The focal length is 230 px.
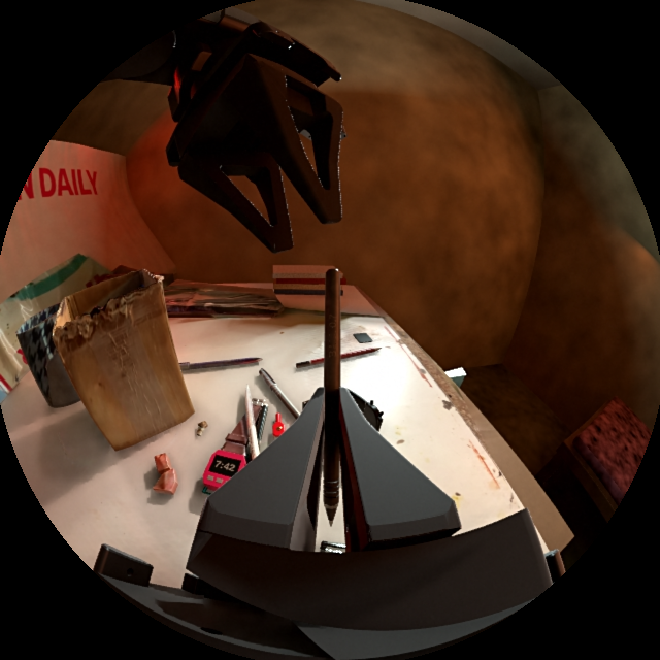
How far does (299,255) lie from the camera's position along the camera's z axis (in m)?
1.153

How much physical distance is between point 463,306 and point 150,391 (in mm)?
1700

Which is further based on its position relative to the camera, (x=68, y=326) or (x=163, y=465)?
(x=163, y=465)

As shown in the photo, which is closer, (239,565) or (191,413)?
(239,565)

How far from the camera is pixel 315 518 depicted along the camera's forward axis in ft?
0.226

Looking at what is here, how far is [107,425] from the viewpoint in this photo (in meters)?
0.151

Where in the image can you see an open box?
[135,342]

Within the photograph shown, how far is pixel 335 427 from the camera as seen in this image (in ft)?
0.332

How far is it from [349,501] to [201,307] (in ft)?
1.811

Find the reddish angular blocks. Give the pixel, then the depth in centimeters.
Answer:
(163, 460), 16.6 centimeters

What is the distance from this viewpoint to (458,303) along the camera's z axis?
142.5 cm

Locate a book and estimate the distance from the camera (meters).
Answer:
(281,270), 0.675 meters

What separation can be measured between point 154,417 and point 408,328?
4.735 feet

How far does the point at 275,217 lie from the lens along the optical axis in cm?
11.6

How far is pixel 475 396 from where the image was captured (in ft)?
4.553

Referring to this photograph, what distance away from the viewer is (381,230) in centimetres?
115.0

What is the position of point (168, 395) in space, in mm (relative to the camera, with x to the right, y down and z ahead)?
(-179, 73, 209)

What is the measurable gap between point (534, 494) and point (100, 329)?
0.481 metres

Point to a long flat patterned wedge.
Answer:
[193,293]

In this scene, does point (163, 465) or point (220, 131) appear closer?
point (220, 131)

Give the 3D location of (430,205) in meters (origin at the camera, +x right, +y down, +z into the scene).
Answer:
(0.572, -0.707, 1.112)
